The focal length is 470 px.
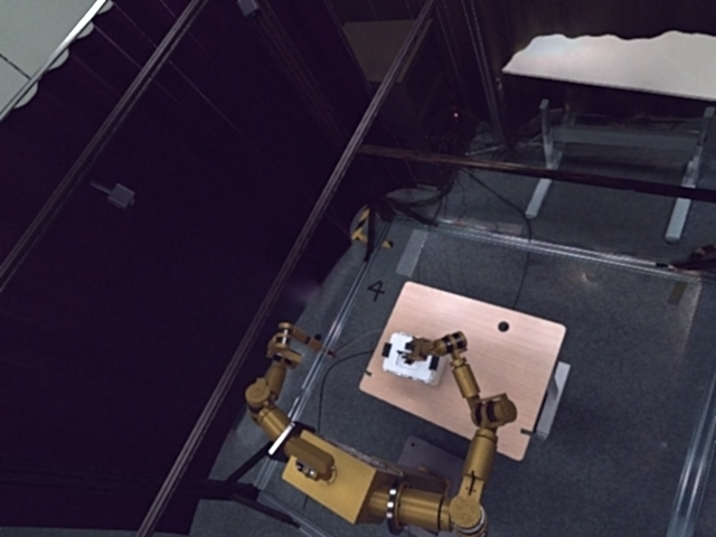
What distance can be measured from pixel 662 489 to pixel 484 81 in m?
2.40

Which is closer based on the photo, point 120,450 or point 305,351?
point 120,450

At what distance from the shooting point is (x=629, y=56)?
249.7 centimetres

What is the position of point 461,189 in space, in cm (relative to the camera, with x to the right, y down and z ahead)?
(72.8, -55.5, 333.1)

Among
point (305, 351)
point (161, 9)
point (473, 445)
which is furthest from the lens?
point (305, 351)

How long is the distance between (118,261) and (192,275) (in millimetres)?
438

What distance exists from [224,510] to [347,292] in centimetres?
159.5

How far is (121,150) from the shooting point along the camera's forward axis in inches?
84.67

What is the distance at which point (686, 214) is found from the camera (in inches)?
103.45

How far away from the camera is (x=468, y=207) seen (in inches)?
127.76

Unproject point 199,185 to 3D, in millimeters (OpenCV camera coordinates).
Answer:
(-841, -443, 2518)

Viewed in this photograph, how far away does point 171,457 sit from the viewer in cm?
289.5

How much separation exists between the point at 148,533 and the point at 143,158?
5.970 feet

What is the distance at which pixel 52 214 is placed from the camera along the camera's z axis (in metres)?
1.59

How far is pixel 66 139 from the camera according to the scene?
2004 mm

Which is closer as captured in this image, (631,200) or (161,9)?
(161,9)

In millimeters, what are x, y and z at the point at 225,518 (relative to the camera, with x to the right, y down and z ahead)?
(-826, 1559, 2954)

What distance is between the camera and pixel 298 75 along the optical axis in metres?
2.32

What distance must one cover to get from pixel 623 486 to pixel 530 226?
1.51 metres

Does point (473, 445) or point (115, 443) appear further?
point (115, 443)

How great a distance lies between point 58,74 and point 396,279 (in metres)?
2.15

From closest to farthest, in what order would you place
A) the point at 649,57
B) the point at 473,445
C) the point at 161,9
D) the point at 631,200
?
1. the point at 473,445
2. the point at 161,9
3. the point at 649,57
4. the point at 631,200

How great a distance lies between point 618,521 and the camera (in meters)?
2.18
